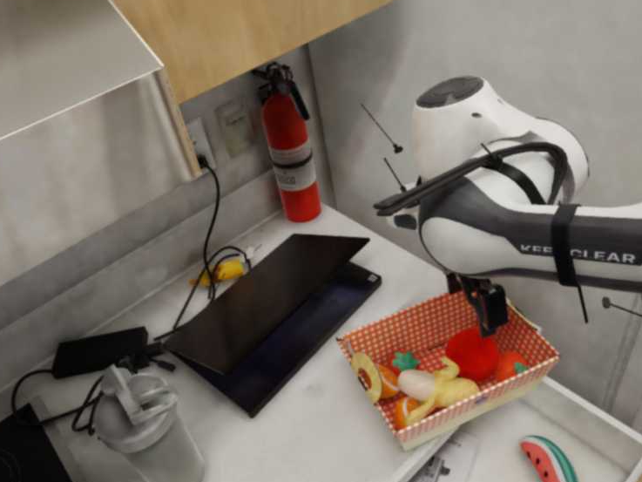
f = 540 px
Tell me how far it is between the black power brick near x=78, y=362 and the banana plush toy near x=427, y=391.
61.2cm
For my depth test, please say which of the black power brick near x=78, y=362 and the banana plush toy near x=427, y=391 is the farther object.
The black power brick
Is the point at x=71, y=138 nearer to the camera than the watermelon plush toy near x=544, y=455, or the other way round?
The point at x=71, y=138
Depth estimate for the black laptop near x=301, y=276, please.
94.8cm
Depth reading at the fire extinguisher near x=292, y=140?
105.6cm
